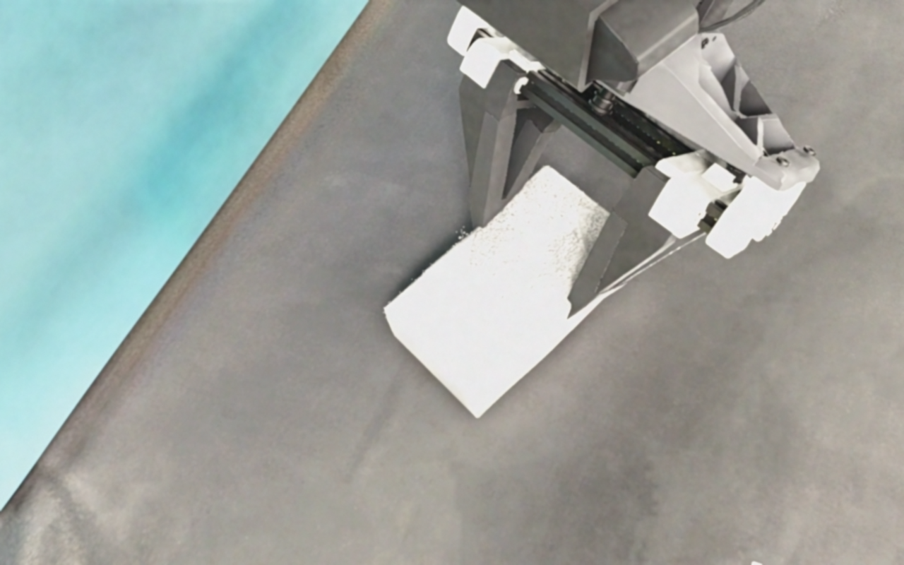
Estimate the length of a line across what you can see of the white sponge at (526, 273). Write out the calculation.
Actual size ≈ 10.5 cm
Edges: (426, 367), (600, 206)
Size in the image = √((600 - 426)² + (367 - 206)²) = 237 px
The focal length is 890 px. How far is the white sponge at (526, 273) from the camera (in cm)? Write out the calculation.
Distance = focal length × actual size / size in the image = 890 × 10.5 / 237 = 39.4 cm
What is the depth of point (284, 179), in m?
0.462
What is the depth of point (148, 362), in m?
0.418
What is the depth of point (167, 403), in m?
0.409
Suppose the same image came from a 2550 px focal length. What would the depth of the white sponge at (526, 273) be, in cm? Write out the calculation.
Distance = focal length × actual size / size in the image = 2550 × 10.5 / 237 = 113.0 cm
